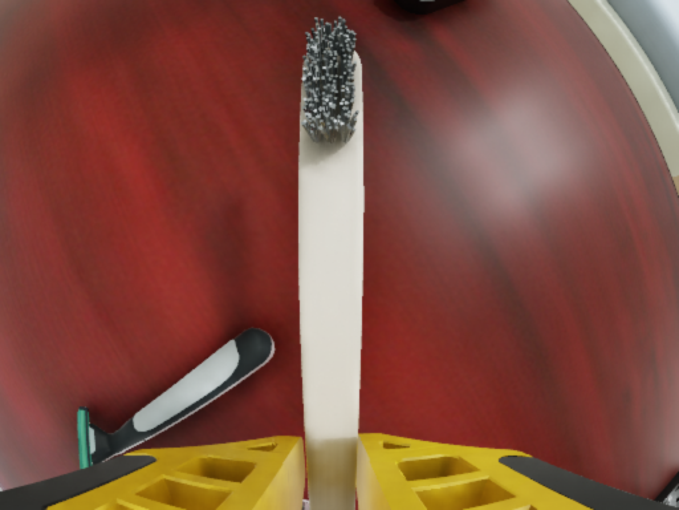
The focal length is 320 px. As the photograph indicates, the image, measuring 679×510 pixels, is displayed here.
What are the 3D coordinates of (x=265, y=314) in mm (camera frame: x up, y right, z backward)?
(-22, -28, -118)

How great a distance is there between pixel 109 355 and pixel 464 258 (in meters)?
0.16

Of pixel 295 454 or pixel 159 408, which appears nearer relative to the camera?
pixel 295 454

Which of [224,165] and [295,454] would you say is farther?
[224,165]

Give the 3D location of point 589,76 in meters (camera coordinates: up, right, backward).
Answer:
(0.097, 0.136, -0.116)

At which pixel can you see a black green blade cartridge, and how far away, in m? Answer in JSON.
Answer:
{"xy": [85, 448], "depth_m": 0.096}

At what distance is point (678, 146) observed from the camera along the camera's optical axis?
616 mm

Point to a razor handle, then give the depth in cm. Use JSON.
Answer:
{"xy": [187, 403], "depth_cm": 10.4}

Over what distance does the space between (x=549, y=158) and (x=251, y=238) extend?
0.13 meters

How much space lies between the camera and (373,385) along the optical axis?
0.12 meters

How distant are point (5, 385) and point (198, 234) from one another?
19.8 cm

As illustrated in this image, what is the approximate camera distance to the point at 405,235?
11.8 cm

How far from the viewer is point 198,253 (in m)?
0.12

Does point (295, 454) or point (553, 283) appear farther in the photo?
point (553, 283)

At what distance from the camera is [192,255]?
0.12 m

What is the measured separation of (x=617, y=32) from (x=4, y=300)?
146.2 cm

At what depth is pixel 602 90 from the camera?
0.12m

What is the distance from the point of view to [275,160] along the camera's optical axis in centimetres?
11.7

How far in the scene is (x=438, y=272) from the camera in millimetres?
118
